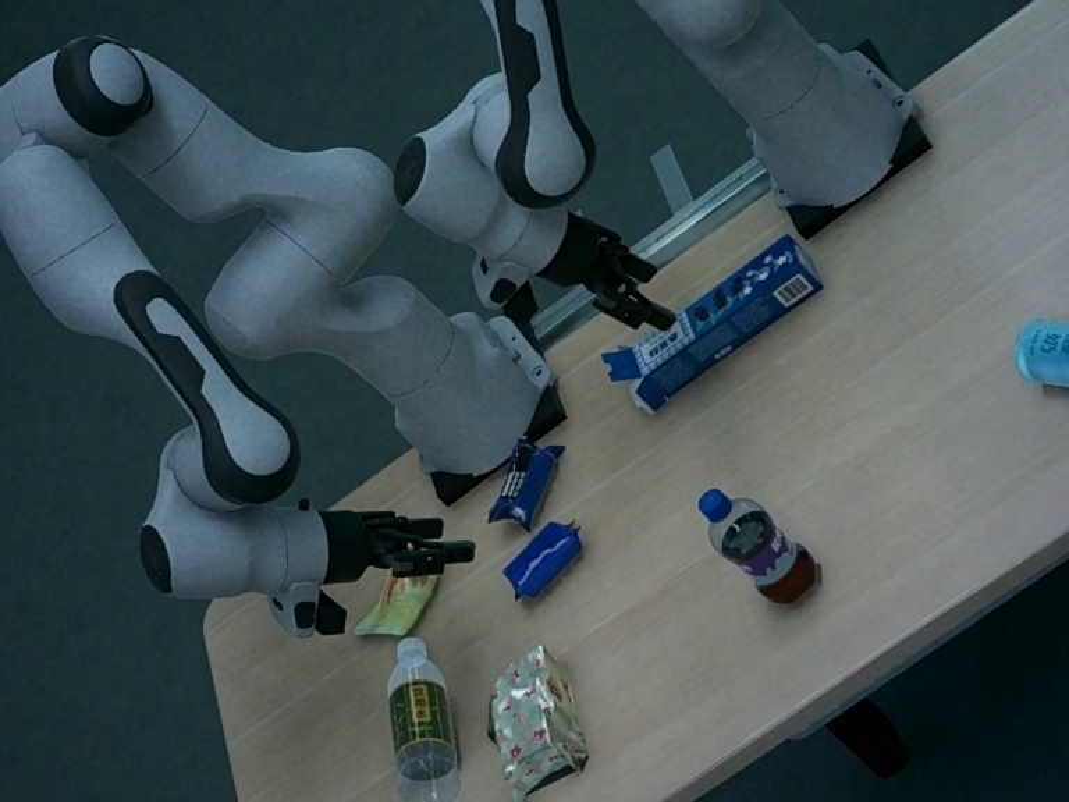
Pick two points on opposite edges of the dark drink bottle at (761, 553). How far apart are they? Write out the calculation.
Physical span ≈ 5.5 cm
Edges: (744, 572), (782, 532)
Apparent span = √((782 - 744)² + (572 - 532)²) = 55 px
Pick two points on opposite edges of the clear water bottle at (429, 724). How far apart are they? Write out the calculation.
Physical span ≈ 6.4 cm
Edges: (391, 730), (452, 722)
Apparent span = √((452 - 391)² + (730 - 722)²) = 62 px
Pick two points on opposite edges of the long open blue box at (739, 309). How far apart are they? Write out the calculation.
Physical span ≈ 22.9 cm
Edges: (633, 380), (812, 262)
Apparent span = √((812 - 633)² + (380 - 262)²) = 214 px
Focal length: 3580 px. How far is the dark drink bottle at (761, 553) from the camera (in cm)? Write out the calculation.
Depth = focal length × physical span / apparent span = 3580 × 5.5 / 55 = 358.0 cm
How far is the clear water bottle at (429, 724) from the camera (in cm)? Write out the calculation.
Depth = focal length × physical span / apparent span = 3580 × 6.4 / 62 = 369.5 cm
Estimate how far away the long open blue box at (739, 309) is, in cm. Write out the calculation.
Depth = focal length × physical span / apparent span = 3580 × 22.9 / 214 = 383.1 cm
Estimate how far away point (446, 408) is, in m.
3.91
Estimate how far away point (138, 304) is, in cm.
350.5
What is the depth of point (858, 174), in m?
3.83
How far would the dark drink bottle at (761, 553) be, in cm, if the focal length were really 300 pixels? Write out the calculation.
Depth = focal length × physical span / apparent span = 300 × 5.5 / 55 = 30.0 cm
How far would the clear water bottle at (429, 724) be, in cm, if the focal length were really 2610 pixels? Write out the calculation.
Depth = focal length × physical span / apparent span = 2610 × 6.4 / 62 = 269.4 cm
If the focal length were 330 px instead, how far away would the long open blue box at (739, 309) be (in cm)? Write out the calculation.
Depth = focal length × physical span / apparent span = 330 × 22.9 / 214 = 35.3 cm
